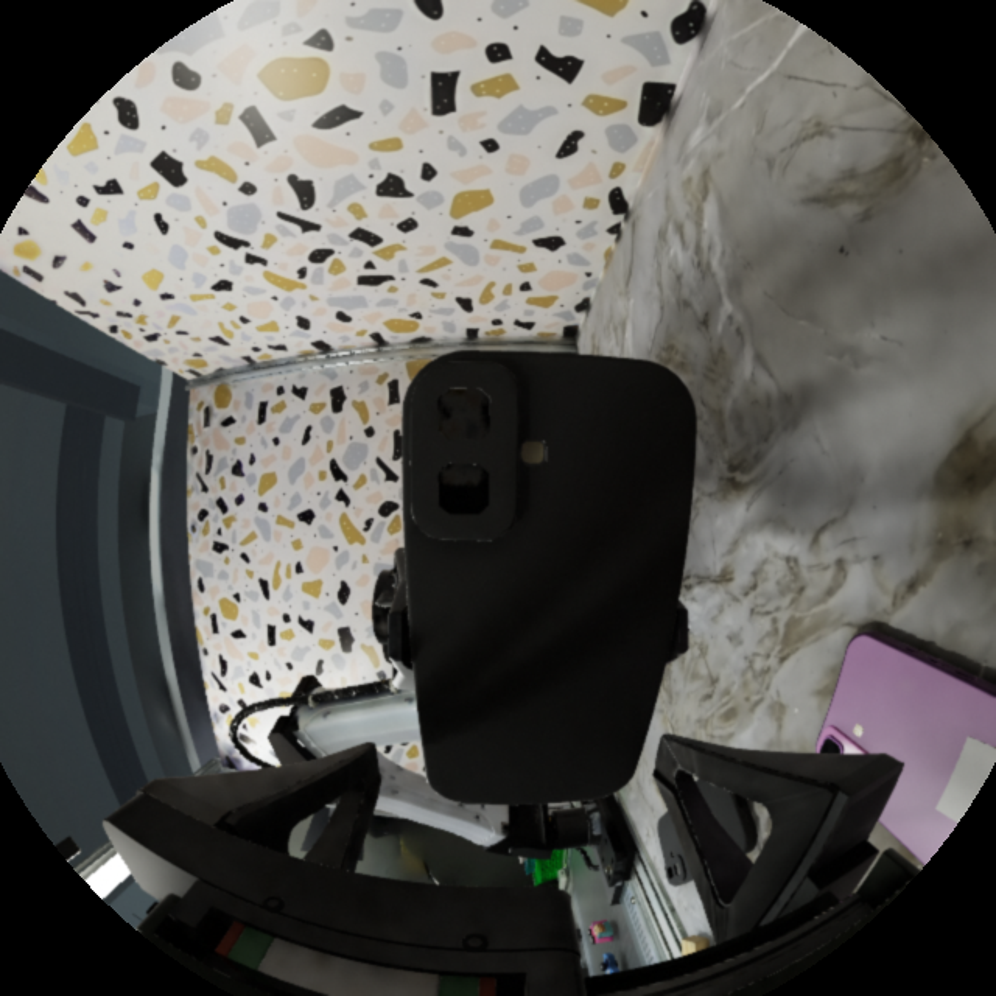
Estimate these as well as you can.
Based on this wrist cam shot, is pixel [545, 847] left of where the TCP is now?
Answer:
no
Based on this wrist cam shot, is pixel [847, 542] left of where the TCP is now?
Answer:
no
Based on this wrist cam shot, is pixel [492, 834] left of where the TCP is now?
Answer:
yes
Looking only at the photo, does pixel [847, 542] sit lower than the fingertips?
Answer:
no
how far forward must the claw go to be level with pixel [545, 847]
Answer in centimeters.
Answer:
26.2 centimeters
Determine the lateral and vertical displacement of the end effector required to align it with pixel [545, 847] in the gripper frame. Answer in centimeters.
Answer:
5.2 centimeters right, 34.2 centimeters down
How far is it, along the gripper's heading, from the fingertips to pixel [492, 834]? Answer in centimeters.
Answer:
25.2 centimeters
